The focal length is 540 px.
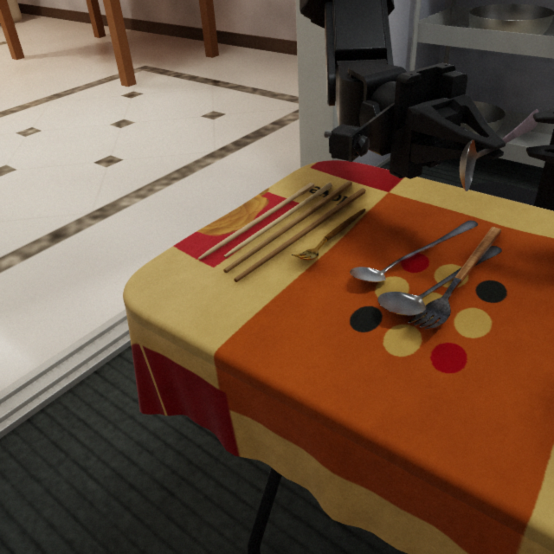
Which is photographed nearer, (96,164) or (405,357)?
(405,357)

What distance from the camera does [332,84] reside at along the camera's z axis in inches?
24.82

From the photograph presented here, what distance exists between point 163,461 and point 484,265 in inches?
28.45

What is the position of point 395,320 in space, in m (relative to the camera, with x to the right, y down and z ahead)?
(0.111, 0.041, 0.508)

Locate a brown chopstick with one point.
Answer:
[304,214]

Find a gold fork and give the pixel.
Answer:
(346, 222)

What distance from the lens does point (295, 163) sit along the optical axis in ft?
6.763

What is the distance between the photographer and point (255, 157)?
6.973 ft

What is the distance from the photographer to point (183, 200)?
6.119 feet

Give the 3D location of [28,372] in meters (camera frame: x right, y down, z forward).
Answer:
(-0.559, 0.215, 1.221)

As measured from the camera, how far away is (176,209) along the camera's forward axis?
1813 mm

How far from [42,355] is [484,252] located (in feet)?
3.482

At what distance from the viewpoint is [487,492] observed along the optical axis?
0.364 metres

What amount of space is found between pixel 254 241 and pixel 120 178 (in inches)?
60.63

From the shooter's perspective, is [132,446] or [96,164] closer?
[132,446]

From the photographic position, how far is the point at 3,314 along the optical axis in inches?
55.42

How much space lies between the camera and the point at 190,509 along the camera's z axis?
94.2 centimetres

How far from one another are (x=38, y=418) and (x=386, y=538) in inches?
34.44

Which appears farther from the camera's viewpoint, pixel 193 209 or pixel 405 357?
pixel 193 209
